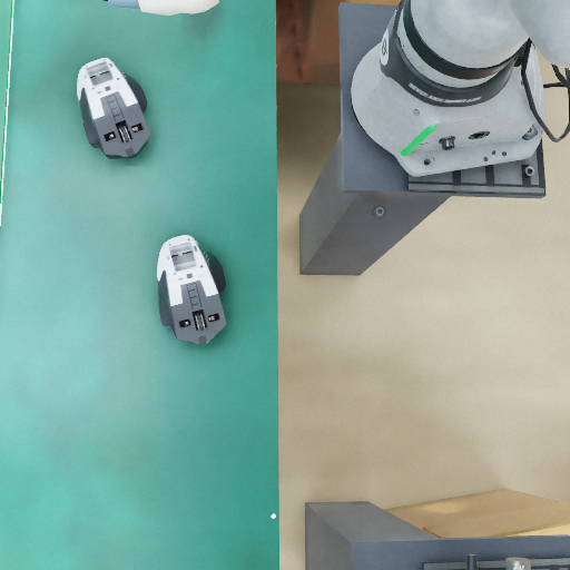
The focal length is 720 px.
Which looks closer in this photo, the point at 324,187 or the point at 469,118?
the point at 469,118

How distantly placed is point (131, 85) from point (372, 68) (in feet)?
0.86

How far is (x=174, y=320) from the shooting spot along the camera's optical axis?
29.12 inches

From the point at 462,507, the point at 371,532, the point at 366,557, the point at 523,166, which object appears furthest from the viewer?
the point at 462,507

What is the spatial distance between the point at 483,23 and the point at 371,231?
2.045 feet

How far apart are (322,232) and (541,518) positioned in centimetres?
59.5

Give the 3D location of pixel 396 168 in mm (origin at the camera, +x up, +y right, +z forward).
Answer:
(133, 128, 827)

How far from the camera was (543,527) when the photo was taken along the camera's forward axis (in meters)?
1.10

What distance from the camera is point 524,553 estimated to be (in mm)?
765

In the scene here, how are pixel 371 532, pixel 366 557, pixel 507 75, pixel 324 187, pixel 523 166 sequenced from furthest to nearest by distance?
pixel 324 187 → pixel 371 532 → pixel 523 166 → pixel 366 557 → pixel 507 75

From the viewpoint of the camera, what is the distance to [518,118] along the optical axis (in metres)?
0.76

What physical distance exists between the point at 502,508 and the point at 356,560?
67.2cm

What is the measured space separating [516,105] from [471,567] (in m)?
0.46

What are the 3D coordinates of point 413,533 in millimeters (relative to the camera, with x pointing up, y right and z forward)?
(-377, 195, 1095)

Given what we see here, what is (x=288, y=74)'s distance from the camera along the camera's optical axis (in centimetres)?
160.2

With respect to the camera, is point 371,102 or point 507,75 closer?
point 507,75

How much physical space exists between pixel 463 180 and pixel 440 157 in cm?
4.8

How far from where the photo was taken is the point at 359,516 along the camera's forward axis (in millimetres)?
1288

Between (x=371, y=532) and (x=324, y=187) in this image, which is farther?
(x=324, y=187)

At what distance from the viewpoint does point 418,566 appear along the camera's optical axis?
29.56 inches

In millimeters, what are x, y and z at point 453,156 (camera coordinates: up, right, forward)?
(143, 187, 802)

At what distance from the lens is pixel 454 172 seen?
2.716 ft

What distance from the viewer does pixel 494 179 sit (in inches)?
32.79
